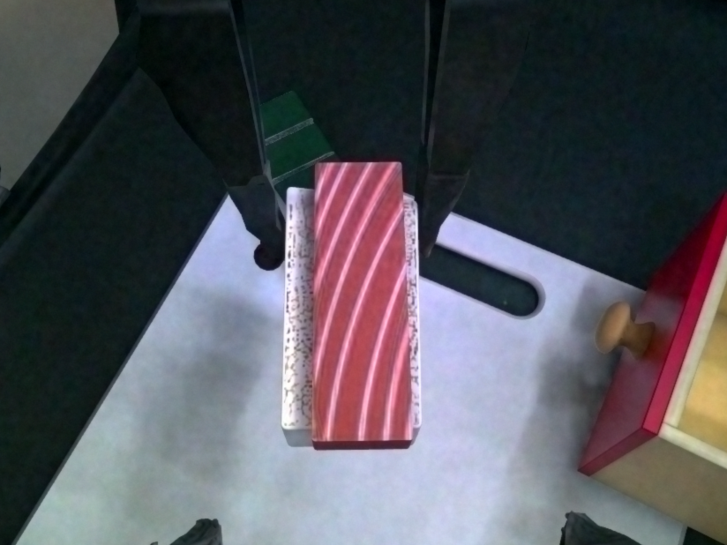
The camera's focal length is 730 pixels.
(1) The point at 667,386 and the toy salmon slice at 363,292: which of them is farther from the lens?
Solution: The farther one is the point at 667,386.
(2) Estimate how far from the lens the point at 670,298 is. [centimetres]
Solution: Its depth is about 31.4 centimeters.
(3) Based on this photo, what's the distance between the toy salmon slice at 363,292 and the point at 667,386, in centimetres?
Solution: Estimated: 14.7 centimeters.
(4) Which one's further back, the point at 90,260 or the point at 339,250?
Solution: The point at 90,260.
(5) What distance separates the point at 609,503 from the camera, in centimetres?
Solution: I'd say 33.9 centimeters.
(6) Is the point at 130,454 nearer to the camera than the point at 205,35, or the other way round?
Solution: the point at 205,35
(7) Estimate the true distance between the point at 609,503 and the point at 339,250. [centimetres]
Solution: They're about 22.4 centimeters apart.
